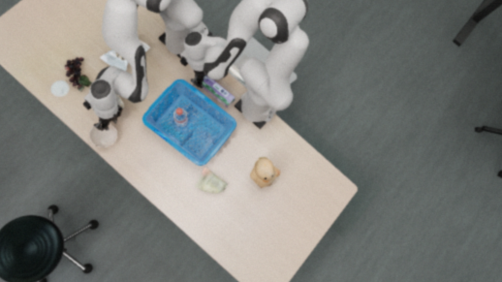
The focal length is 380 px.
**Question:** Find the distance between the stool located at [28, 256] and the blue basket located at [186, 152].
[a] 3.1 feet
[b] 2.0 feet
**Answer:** [a] 3.1 feet

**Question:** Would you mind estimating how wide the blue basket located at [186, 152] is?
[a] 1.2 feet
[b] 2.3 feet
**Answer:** [a] 1.2 feet

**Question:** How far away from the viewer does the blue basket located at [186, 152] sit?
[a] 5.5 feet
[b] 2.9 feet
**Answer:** [a] 5.5 feet

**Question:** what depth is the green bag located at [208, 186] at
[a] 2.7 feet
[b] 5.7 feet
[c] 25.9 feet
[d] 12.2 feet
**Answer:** [b] 5.7 feet

